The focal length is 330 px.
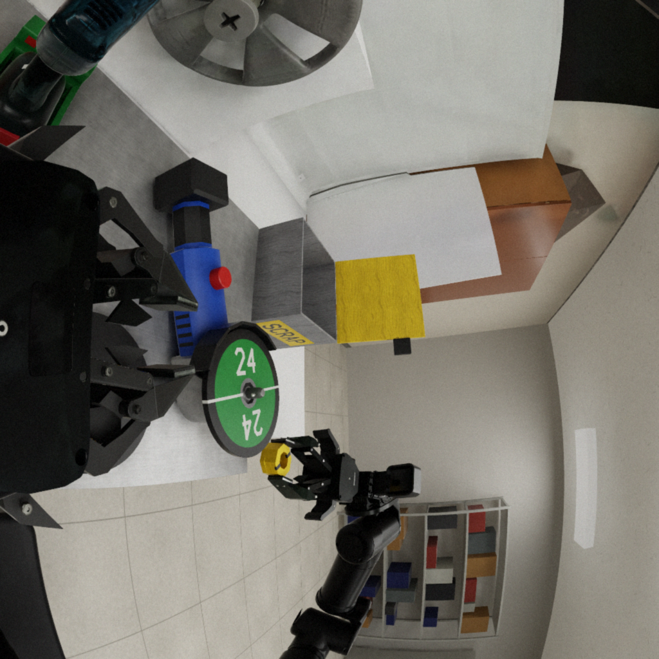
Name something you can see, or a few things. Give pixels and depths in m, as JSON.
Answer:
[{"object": "nut", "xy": [278, 457], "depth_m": 0.384}]

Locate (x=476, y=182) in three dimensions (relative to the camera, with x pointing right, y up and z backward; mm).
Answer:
(534, 534, -1021)

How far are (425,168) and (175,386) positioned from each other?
4.144 feet

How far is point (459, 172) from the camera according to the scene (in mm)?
1052

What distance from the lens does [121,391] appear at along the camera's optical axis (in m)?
0.120

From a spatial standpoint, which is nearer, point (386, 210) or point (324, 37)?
point (324, 37)

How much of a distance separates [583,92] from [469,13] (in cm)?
57.5

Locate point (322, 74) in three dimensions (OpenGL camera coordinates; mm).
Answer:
(-13, 433, -438)

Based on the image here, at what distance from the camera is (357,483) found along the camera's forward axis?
46.7cm

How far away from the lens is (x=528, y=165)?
3.709 feet

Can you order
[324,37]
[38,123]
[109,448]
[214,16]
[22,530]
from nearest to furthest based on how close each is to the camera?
[109,448]
[38,123]
[214,16]
[324,37]
[22,530]

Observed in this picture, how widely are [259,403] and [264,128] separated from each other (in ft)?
3.037

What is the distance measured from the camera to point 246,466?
0.445 meters

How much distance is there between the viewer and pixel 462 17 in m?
0.524

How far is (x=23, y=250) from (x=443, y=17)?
1.005m

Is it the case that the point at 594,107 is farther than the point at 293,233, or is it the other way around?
the point at 594,107

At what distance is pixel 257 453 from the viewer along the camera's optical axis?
13.27 inches

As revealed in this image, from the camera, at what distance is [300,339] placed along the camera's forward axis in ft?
2.122
